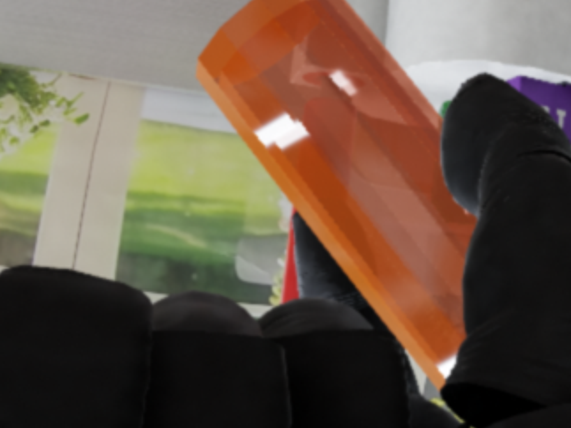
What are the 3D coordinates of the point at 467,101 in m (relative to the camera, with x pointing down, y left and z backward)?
(-0.019, -0.031, -0.088)

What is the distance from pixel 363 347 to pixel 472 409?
2.2cm

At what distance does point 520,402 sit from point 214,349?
0.147 ft

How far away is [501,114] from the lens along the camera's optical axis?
0.080 metres

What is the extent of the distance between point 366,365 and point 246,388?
1.5 centimetres

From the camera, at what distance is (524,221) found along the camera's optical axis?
0.061 metres

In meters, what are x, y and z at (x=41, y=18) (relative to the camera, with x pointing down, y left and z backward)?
(-0.137, 0.179, -0.349)

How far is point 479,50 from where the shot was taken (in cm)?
14.7

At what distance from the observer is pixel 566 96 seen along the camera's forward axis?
15.7 cm

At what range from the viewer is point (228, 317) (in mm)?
67

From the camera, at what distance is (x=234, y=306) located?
78 mm

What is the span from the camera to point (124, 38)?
381 mm

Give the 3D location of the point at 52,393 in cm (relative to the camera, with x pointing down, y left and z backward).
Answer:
(1.5, 1.9, -4.0)

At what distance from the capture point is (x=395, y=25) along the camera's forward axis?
173 mm

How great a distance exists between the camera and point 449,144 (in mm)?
88

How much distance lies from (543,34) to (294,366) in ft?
0.449

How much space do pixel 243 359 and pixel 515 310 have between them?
2.8cm
